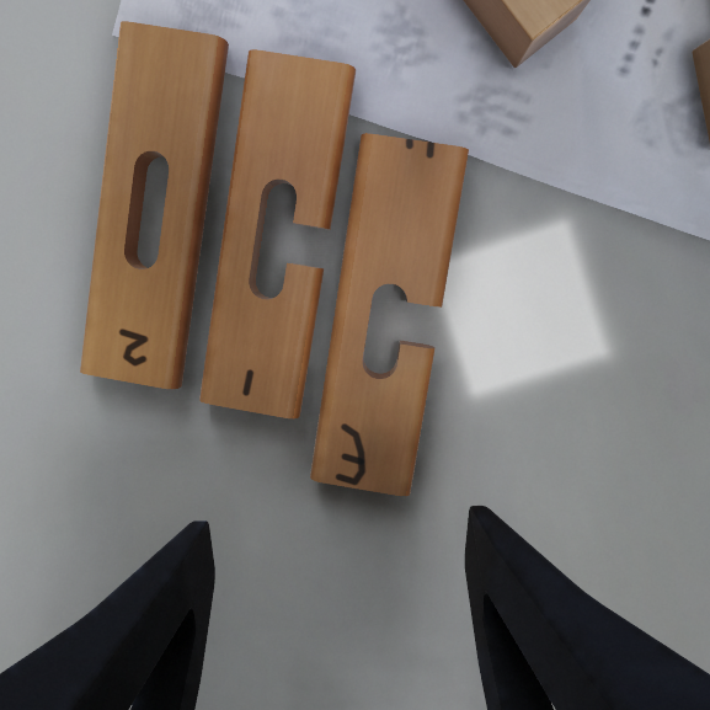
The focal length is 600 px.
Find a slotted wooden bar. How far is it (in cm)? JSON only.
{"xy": [181, 74], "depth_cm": 15.3}
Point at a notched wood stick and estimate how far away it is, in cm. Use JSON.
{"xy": [380, 426], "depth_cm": 16.0}
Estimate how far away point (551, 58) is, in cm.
15.5
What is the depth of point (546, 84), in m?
0.16
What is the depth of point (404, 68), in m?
0.16
